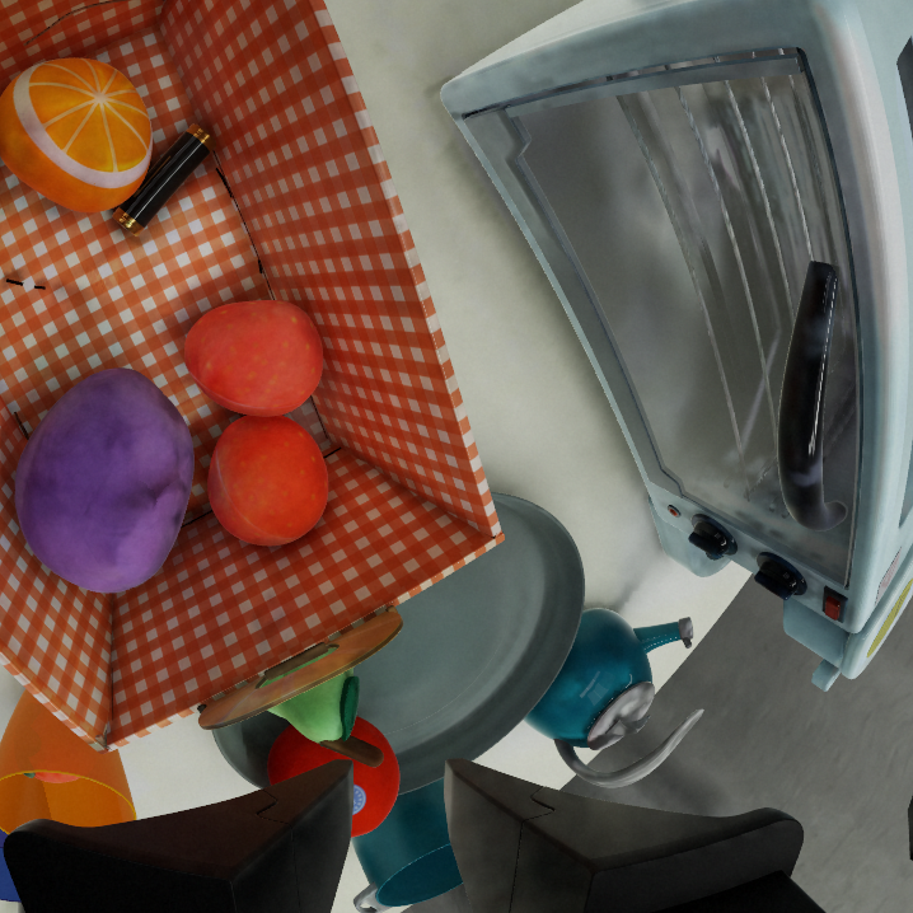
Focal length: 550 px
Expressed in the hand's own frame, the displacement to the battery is 9 cm left, 17 cm up and 7 cm forward.
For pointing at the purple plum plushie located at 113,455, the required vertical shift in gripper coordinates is up.
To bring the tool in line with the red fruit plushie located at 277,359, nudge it left.
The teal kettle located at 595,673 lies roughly 31 cm from the fingertips.
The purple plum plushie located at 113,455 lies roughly 13 cm from the fingertips.
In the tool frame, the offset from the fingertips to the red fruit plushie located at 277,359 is 4 cm left, 11 cm up and 8 cm forward.
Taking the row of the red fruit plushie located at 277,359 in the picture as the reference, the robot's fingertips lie below it.
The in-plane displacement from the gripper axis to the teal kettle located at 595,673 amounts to 15 cm right and 9 cm down.
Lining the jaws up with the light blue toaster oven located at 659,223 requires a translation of 9 cm right and 15 cm up.
